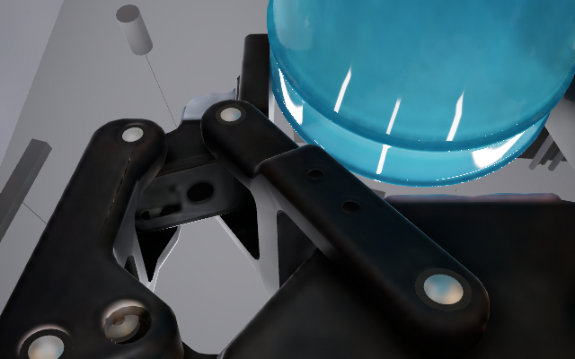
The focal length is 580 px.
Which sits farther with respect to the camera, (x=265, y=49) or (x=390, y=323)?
(x=265, y=49)

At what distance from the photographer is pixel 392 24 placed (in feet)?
0.316

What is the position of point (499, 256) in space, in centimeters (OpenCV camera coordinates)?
(3.2, 1.1, 8.7)

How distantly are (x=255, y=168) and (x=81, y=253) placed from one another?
3.1cm

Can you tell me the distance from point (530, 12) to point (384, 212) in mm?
39

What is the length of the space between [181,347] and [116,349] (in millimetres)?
10

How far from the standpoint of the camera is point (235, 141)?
107 millimetres

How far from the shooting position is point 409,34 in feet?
0.317

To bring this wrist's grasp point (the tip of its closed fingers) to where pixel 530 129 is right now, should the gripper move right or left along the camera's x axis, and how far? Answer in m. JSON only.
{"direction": "right", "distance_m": 0.022}

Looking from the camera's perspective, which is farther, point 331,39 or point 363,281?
point 331,39

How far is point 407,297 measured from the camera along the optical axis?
0.238 feet

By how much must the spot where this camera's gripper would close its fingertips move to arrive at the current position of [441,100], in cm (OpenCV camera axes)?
(-0.3, 2.1, -5.5)

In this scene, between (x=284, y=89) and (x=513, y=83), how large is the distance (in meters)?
0.051

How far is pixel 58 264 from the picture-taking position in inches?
3.30

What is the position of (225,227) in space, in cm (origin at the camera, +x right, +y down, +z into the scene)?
(-1.3, 1.0, 12.4)

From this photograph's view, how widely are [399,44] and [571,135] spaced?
0.210 ft

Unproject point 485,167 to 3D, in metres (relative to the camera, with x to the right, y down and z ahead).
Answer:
(0.045, -0.003, 0.133)

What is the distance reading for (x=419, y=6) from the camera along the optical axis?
9.1 centimetres

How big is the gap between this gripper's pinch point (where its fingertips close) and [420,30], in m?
0.070

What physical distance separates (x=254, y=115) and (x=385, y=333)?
0.054 metres

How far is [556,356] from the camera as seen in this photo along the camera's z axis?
0.073 metres

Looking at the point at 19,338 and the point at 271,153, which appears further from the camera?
the point at 271,153

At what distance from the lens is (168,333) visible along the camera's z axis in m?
0.075

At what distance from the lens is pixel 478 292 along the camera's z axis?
0.239 ft

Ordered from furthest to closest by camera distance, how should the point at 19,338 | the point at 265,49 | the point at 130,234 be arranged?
the point at 265,49
the point at 130,234
the point at 19,338

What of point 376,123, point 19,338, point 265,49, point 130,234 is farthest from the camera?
point 265,49
